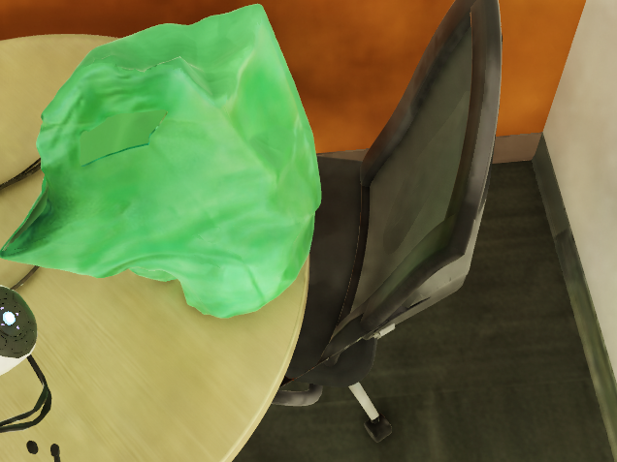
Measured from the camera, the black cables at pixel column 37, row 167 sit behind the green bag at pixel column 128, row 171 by 11.6 in.
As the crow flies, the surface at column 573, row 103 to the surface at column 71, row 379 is 48.6 in.
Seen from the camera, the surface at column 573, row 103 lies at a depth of 64.0 in.
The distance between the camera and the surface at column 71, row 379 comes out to 36.8 in.
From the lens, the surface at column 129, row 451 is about 34.7 in away.
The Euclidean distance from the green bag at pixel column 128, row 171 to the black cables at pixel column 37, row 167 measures 14.3 in.
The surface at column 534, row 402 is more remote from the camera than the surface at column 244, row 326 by 26.0 in.
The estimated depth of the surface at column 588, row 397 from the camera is 63.5 in.
